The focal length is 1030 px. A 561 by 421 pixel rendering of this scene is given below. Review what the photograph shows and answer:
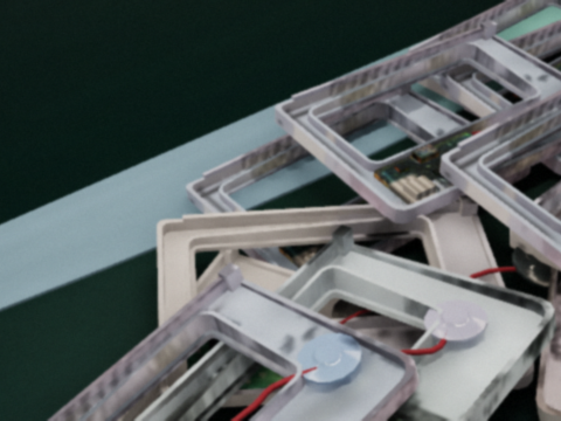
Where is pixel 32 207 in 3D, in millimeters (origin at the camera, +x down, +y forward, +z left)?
(-1, 352, 85)

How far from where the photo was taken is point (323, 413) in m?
0.23

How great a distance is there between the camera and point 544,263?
0.29m

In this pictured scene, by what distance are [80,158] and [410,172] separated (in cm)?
12.9

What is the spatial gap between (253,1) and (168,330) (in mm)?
233

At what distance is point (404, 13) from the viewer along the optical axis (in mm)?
434

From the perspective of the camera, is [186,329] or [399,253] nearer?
[186,329]

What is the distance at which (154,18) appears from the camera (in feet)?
1.49

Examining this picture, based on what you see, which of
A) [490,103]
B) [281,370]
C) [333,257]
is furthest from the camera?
[490,103]

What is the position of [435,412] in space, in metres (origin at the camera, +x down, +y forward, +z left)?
(0.045, 0.233, -0.035)

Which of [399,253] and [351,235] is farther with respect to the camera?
[399,253]

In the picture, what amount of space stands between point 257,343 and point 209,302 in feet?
0.09

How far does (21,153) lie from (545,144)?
0.611ft

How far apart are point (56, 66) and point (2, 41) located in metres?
0.04

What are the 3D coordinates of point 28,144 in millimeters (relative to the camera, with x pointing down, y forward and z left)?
(-25, 383, 94)

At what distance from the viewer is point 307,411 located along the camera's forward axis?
0.751ft

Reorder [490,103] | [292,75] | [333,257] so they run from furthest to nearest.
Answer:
[292,75]
[490,103]
[333,257]

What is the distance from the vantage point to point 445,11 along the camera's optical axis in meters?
0.43

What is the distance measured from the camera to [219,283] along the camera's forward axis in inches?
10.50

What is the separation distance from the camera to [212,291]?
0.27 m

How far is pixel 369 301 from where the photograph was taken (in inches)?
10.57

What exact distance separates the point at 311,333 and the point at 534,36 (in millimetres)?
181
